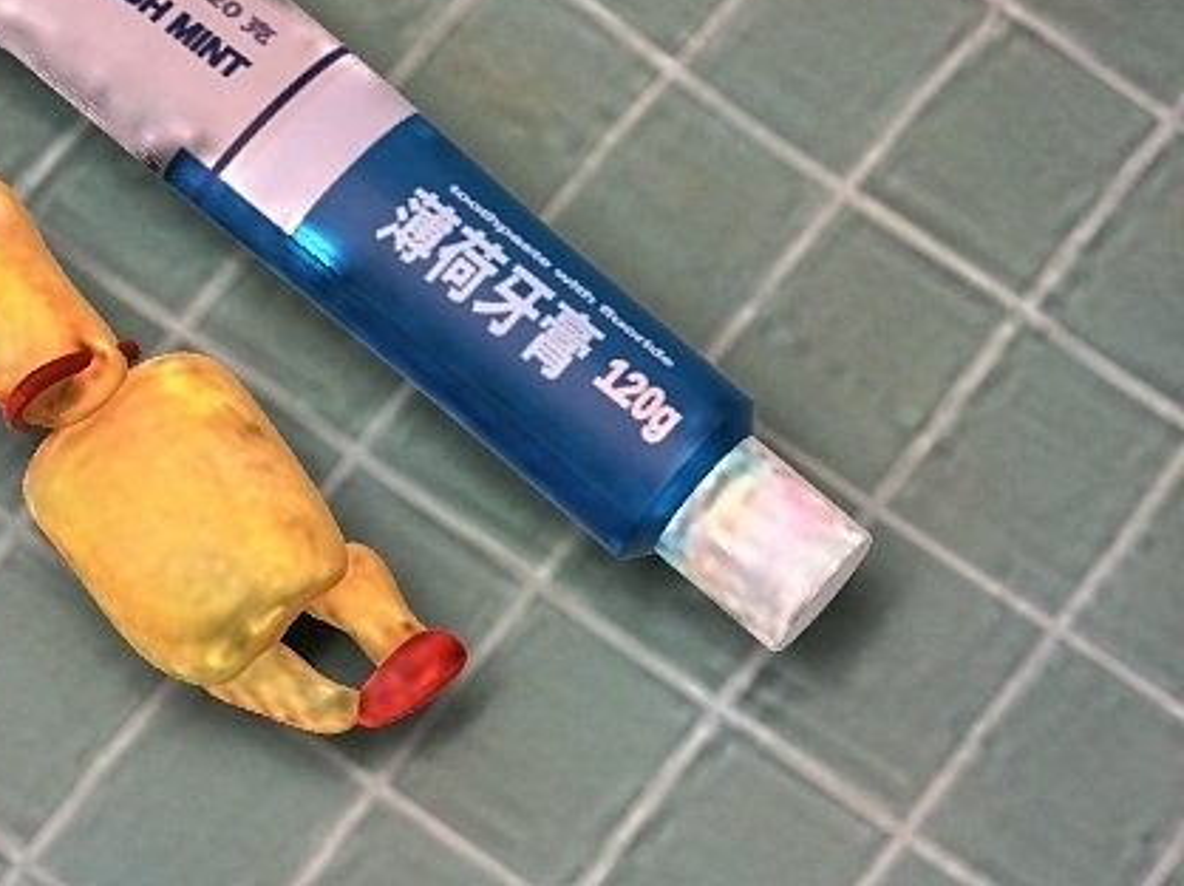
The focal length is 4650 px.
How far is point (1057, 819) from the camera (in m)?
0.83
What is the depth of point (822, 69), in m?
0.88
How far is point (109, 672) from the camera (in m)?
0.82
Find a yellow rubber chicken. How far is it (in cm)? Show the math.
Pixel: (131, 502)
Edge pixels: (35, 520), (217, 365)
Size in the image = sqrt((217 - 35)**2 + (520 - 365)**2) = 239 px
Actual size ~ 4.2 cm
Depth = focal length * actual size / size in the image = 4650 * 4.2 / 239 = 81.7 cm
